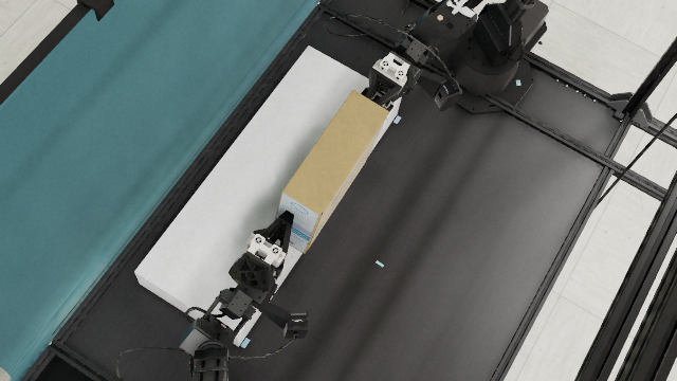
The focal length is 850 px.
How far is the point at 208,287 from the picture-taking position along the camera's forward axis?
1458 millimetres

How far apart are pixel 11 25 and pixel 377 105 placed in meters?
1.657

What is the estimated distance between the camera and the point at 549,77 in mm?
1770

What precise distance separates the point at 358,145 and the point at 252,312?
30.6 cm

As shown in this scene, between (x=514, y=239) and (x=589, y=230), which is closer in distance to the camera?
(x=514, y=239)

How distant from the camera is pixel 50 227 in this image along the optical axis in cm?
124.3

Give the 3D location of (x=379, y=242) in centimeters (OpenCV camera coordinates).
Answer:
(7.6, 9.7, 158.7)

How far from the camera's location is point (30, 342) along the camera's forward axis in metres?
1.399

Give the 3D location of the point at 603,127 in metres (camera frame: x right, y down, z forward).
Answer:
(0.537, -0.128, 1.729)

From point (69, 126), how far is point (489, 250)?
2.667 feet

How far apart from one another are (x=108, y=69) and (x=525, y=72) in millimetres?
928

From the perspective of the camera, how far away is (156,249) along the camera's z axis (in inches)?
58.26

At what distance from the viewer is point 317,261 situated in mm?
1562

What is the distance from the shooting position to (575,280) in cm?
238.0

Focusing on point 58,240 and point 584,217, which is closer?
point 58,240

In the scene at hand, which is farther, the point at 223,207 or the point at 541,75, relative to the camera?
the point at 541,75

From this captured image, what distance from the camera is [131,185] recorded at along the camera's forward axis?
143.4 centimetres
